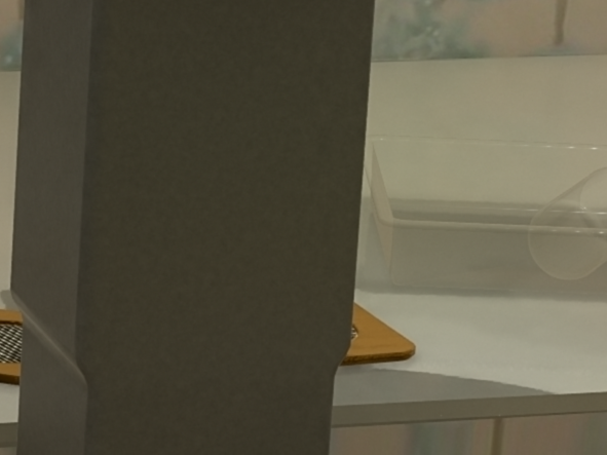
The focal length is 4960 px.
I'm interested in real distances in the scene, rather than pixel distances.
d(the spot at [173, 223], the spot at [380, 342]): 0.5 m.
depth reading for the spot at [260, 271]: 3.1 m.
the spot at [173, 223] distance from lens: 3.1 m.
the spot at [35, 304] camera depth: 3.2 m.
